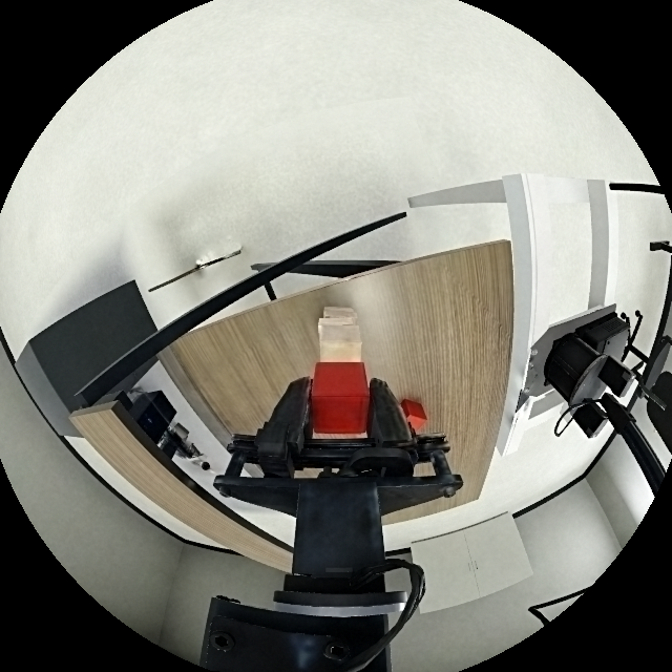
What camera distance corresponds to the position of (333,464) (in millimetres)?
98

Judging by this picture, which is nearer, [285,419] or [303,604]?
[303,604]

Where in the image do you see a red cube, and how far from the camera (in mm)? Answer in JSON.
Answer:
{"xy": [341, 400], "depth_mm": 118}

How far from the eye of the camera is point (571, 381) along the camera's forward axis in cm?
22.1

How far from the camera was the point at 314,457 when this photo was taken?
95mm

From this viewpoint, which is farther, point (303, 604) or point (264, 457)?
point (264, 457)

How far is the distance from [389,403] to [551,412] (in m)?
0.57

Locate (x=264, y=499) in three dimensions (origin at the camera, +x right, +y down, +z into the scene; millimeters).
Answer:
(-29, 66, 81)

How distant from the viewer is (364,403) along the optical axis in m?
0.12

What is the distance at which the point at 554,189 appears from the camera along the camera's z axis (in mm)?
203

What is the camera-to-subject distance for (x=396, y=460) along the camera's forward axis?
8.2 cm

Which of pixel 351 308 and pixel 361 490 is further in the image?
pixel 351 308

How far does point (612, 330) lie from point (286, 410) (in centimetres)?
47.2

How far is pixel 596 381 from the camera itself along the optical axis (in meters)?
0.20

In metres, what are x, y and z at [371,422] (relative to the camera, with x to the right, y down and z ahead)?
(0.018, 0.043, 0.117)

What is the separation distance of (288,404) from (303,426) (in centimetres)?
1.6

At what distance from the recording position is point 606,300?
0.23 meters

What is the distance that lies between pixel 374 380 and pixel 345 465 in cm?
5.7
